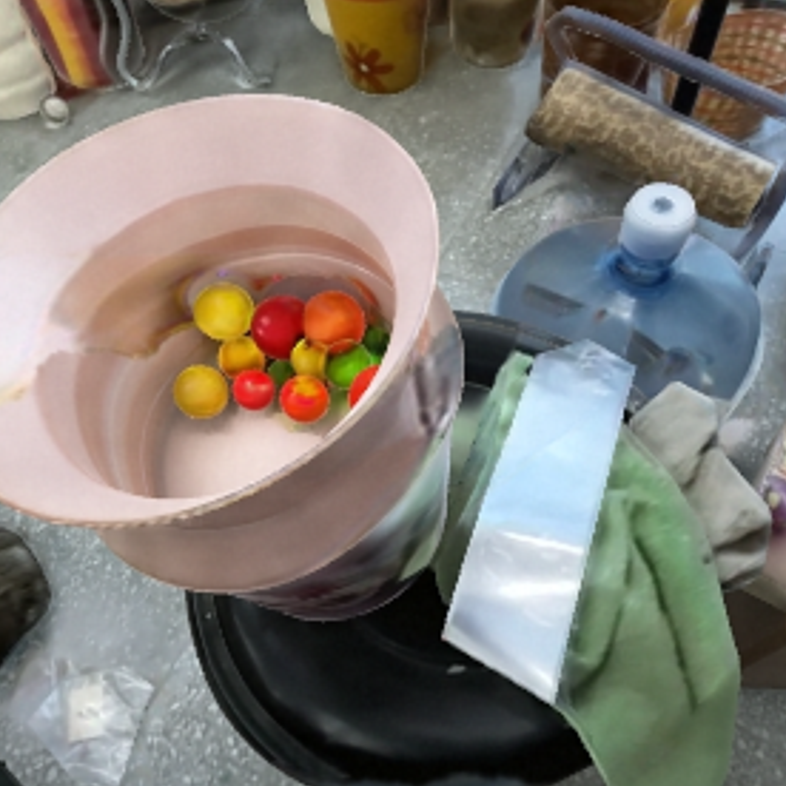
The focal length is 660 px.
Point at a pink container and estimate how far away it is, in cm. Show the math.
Position in the image: (223, 180)
Endpoints: (102, 543), (322, 103)
Size in pixels = sqrt((322 - 102)^2 + (543 - 103)^2) = 492 px
True size: about 18.4 cm
Distance = focal length * true size / size in pixels = 660 * 18.4 / 492 = 24.7 cm
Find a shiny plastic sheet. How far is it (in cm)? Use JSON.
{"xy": [559, 422], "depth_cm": 36.4}
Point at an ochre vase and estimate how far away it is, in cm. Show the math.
Position in the image: (377, 52)
Endpoints: (324, 7), (430, 7)
Size in pixels = 430 - 324 = 106 px
True size: about 18.5 cm
Distance = focal length * true size / size in pixels = 660 * 18.5 / 106 = 115.2 cm
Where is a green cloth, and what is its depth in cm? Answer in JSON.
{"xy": [664, 627], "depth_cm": 32.8}
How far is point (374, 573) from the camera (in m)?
0.307
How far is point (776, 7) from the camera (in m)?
1.149
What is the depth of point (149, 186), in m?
0.269
